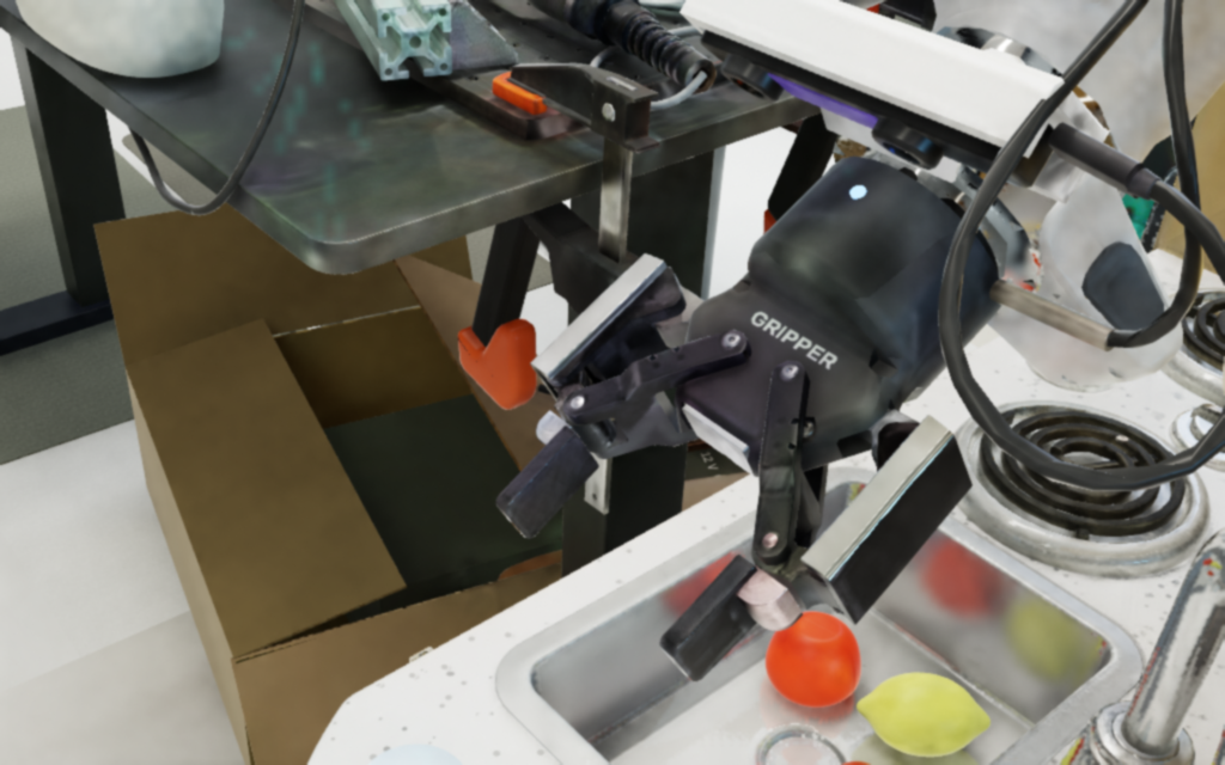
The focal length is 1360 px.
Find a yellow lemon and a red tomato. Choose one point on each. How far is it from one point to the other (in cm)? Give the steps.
Yellow lemon: pixel (938, 720), depth ≈ 62.1 cm
Red tomato: pixel (809, 666), depth ≈ 64.6 cm
Difference across the image ≈ 5.9 cm
Depth difference = 64.6 − 62.1 = 2.5 cm
Total distance = √(difference across the image² + depth difference²) = √(5.9² + 2.5²) = 6.4 cm
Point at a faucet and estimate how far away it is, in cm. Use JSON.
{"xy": [1199, 595], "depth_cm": 42.7}
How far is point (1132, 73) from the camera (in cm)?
43.6
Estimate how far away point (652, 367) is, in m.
0.45
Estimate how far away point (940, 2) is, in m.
0.47
